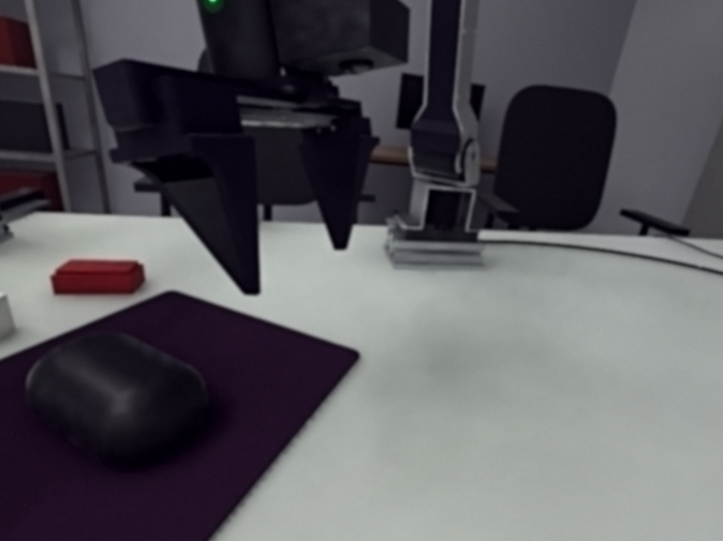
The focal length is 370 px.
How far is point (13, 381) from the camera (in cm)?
23.1
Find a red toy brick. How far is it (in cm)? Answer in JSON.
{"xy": [126, 274], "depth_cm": 34.3}
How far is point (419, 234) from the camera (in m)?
0.48
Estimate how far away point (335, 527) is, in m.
0.17
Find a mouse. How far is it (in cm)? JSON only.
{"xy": [108, 391], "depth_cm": 18.9}
